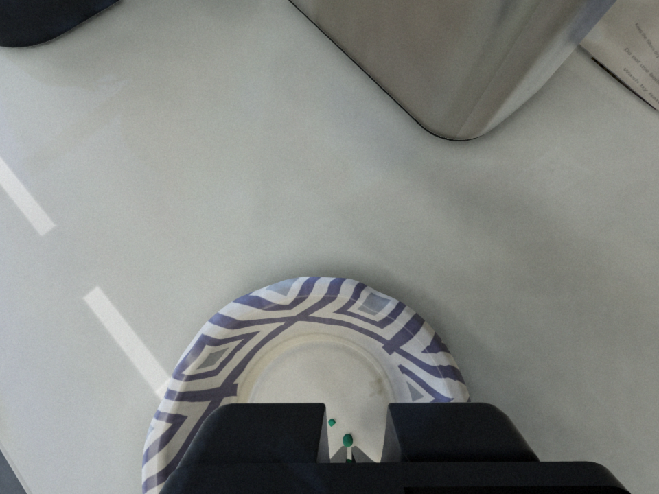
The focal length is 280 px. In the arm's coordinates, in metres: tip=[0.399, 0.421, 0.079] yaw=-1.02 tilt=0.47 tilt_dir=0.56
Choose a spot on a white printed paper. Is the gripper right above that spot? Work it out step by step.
White printed paper: at (646, 34)
Where the gripper would land: (348, 441)
Error right in the picture ~ 0.239 m
Error up in the picture ~ 0.279 m
Picture right, in the arm's axes = (cos(yaw), sin(yaw)) = (cos(-1.02), sin(-1.02)) = (0.523, -0.852)
Picture up, in the arm's axes = (-sin(yaw), cos(yaw)) = (0.852, 0.523)
Move = error right * picture right + error up * picture up = 0.239 * (0.523, -0.852) + 0.279 * (0.852, 0.523) = (0.363, -0.058) m
Goal = tip + move = (0.399, 0.421) + (0.363, -0.058) = (0.762, 0.363) m
Length of the move = sqrt(0.363**2 + (-0.058)**2) = 0.368 m
Lined up (within 0.02 m)? 0.368 >= 0.02, so no
